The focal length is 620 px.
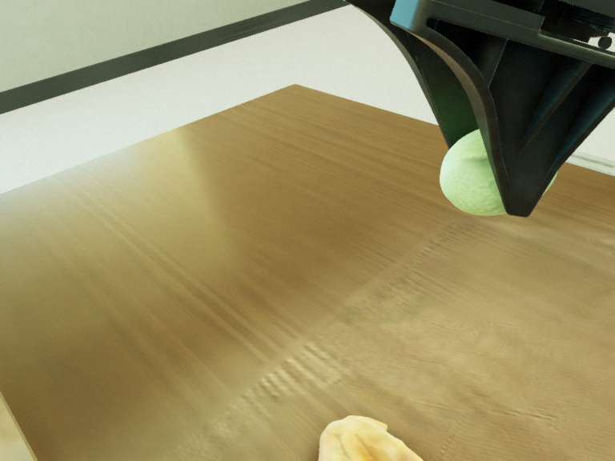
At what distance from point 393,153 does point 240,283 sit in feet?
0.625

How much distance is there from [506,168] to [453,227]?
0.124 metres

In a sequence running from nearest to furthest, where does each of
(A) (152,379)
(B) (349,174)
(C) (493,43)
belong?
(C) (493,43), (A) (152,379), (B) (349,174)

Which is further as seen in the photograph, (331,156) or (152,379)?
(331,156)

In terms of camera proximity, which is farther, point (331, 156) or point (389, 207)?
point (331, 156)

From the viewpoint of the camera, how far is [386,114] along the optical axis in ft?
1.861

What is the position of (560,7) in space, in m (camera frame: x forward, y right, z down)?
(0.257, 0.104, -0.092)

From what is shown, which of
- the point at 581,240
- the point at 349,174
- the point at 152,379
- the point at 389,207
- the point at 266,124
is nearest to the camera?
the point at 152,379

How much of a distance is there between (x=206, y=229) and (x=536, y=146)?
0.236 m

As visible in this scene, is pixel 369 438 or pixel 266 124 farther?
pixel 266 124

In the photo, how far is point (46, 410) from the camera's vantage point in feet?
0.987

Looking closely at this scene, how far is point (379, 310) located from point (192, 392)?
10.6 centimetres

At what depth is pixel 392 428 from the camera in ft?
0.872

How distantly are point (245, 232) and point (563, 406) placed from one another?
22.9 cm

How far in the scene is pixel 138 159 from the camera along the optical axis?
0.550 metres

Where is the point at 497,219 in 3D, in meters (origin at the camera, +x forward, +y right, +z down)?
(0.395, 0.120, -0.007)

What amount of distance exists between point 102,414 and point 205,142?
31.7cm

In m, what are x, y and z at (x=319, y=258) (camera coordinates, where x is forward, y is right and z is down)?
(0.382, 0.007, 0.017)

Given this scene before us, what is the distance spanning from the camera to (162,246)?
16.44 inches

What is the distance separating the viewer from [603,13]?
0.236 meters

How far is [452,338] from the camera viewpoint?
12.13 inches

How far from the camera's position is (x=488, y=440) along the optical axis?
25.5 centimetres

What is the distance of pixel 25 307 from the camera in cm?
37.7
